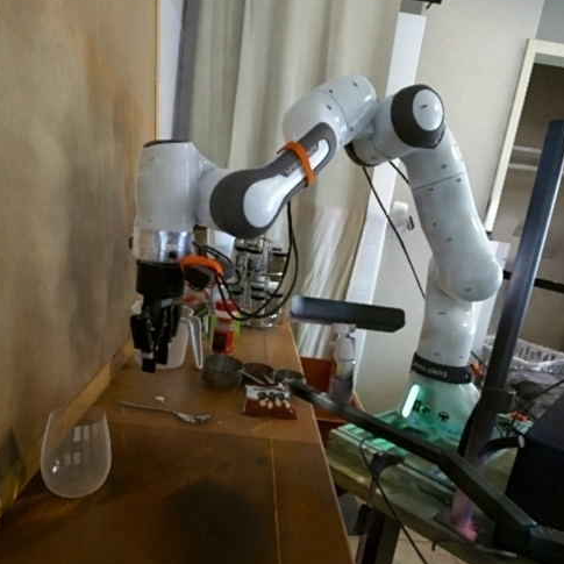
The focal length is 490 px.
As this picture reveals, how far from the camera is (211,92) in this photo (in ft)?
6.829

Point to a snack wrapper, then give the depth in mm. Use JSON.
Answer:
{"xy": [271, 398], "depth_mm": 872}

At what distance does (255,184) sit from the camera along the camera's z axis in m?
0.707

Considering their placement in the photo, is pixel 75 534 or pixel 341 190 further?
pixel 341 190

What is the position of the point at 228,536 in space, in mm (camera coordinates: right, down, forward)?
(-60, 288, 524)

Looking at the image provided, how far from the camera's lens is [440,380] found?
3.362 ft

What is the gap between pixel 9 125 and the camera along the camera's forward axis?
525 mm

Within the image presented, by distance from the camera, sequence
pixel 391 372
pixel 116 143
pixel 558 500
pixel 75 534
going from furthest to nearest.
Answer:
pixel 391 372 → pixel 116 143 → pixel 558 500 → pixel 75 534

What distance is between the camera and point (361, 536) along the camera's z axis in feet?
2.789

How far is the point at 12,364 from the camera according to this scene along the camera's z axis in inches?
20.94

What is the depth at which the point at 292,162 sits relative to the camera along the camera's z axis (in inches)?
29.76

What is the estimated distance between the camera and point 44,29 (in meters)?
0.607

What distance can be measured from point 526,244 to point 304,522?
48.3cm

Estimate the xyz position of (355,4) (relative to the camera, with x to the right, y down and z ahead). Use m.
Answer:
(0.289, -1.090, 2.090)

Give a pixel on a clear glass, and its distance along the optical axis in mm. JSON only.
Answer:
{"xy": [86, 427], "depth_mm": 536}

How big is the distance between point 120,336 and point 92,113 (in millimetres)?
420

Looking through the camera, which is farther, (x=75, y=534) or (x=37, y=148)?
(x=37, y=148)

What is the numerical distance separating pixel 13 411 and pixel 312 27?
78.33 inches

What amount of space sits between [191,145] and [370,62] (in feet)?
5.327
